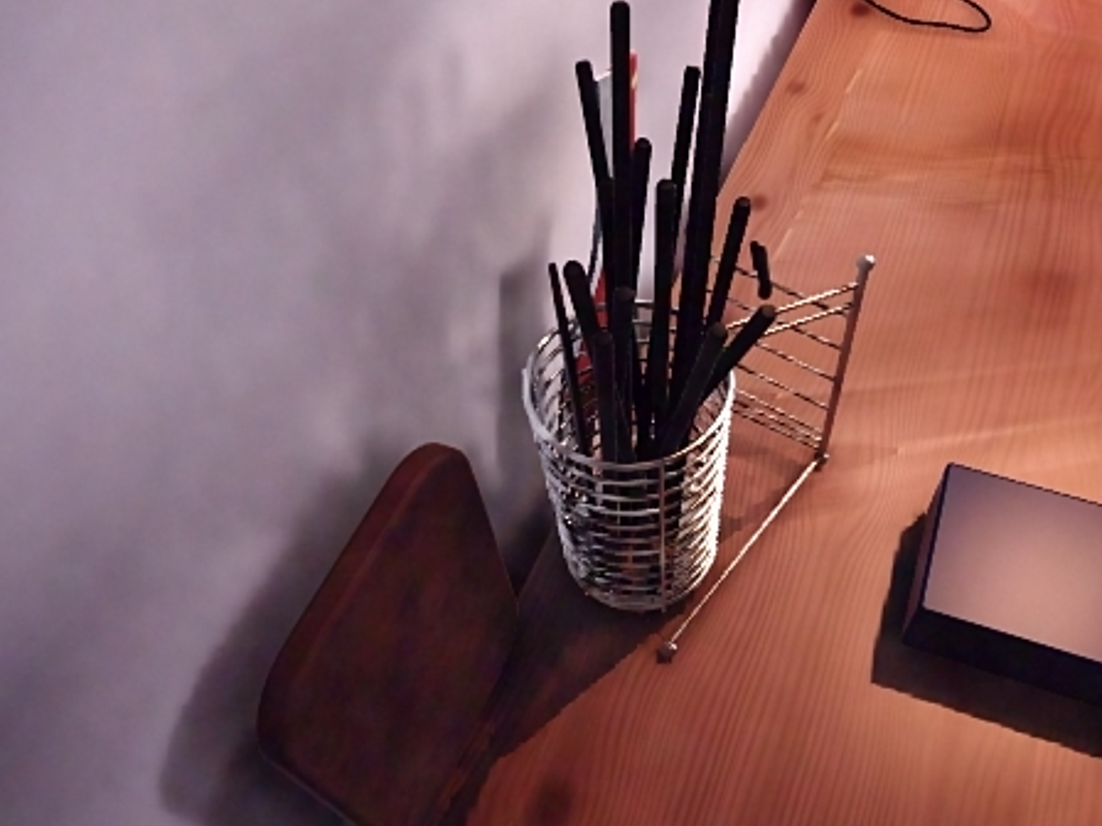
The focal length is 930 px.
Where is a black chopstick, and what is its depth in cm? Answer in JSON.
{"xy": [660, 310], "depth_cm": 34.1}
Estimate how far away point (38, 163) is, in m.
0.186
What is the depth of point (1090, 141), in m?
0.698
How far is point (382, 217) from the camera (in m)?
0.308
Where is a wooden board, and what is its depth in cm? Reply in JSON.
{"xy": [372, 679], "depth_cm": 32.4}
